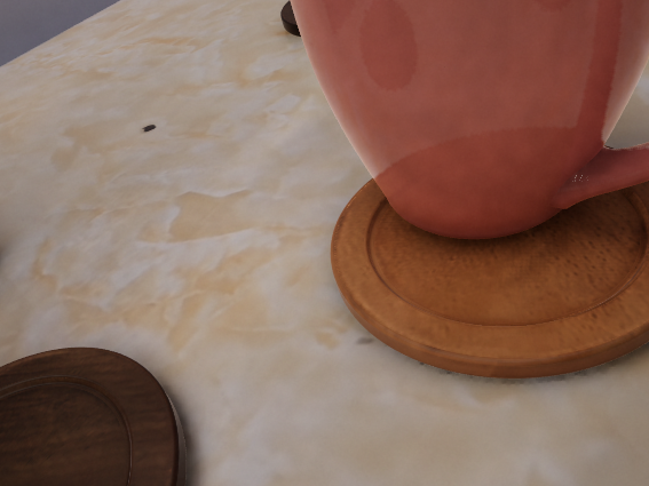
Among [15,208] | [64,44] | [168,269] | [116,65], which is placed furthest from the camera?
[64,44]

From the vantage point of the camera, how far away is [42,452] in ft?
0.43

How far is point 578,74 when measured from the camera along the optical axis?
0.354 feet

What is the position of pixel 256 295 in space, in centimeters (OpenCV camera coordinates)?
(-2.0, 1.6, 16.6)

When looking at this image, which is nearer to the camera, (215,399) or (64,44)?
(215,399)

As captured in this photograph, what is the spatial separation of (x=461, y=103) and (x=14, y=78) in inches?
15.46

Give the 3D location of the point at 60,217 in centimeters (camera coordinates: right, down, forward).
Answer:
(-11.1, -1.1, 22.7)

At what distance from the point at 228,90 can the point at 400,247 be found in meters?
0.17

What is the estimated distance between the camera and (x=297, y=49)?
305mm

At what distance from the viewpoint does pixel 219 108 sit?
0.27 meters

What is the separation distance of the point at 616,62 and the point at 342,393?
9.0cm

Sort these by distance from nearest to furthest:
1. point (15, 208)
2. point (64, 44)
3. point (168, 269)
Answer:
point (168, 269) < point (15, 208) < point (64, 44)

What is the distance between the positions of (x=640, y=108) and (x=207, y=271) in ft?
0.50

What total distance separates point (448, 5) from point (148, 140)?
198mm

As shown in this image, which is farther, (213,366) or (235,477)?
(213,366)

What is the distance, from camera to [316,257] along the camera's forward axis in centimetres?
17.3

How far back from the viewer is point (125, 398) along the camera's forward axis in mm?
137

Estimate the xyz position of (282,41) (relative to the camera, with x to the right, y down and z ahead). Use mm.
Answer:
(-24, -115, 319)

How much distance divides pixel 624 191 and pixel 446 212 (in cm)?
5.2

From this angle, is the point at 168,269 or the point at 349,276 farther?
the point at 168,269

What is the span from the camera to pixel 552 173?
13.0 centimetres

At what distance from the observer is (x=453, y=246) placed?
0.509 feet

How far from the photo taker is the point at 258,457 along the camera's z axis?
12.6 centimetres
